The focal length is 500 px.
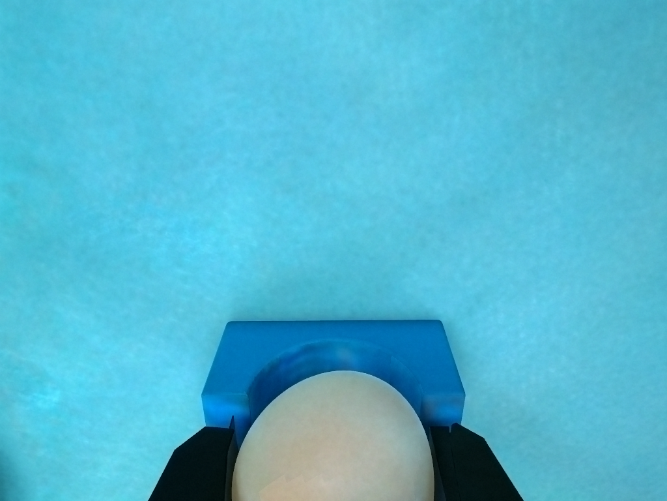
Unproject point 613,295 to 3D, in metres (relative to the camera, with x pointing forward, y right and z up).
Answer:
(0.132, 0.075, -0.012)

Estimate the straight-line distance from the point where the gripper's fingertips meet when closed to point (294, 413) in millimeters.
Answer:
26

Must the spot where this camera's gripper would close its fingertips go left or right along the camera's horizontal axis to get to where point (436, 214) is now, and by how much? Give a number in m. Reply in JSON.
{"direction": "right", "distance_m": 0.025}

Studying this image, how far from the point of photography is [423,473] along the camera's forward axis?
0.09 metres

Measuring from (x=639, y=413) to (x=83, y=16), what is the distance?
18.2 cm

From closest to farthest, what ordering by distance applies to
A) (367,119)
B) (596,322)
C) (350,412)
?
1. (350,412)
2. (367,119)
3. (596,322)

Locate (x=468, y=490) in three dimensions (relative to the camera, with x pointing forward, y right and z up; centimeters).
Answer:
(9.1, 2.5, -4.4)

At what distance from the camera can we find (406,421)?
0.09 metres

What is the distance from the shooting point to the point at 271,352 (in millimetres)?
123

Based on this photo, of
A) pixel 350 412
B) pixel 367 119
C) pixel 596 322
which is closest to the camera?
pixel 350 412

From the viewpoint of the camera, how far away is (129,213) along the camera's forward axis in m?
0.12

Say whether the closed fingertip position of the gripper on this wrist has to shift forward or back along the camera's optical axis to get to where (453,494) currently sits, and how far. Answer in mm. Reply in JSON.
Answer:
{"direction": "back", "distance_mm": 22}

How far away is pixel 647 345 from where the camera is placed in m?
0.14

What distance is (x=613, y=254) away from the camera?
0.13m

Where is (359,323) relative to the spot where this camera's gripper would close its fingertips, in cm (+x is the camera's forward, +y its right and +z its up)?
(2.1, 0.7, 2.5)

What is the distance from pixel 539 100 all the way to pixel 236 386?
93 millimetres

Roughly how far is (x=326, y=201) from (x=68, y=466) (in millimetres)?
126

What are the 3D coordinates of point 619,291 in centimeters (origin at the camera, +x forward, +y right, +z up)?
(13.2, 7.6, -1.1)

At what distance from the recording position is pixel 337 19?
102 mm

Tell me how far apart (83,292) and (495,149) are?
0.363ft

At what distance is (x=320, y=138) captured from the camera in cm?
11.3

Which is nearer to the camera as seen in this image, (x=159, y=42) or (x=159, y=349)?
(x=159, y=42)

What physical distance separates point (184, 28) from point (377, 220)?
0.197 feet

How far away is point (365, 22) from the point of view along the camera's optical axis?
4.02 inches

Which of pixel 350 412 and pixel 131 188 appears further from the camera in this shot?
pixel 131 188

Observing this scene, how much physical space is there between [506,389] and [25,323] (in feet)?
0.45

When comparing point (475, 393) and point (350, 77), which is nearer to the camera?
point (350, 77)
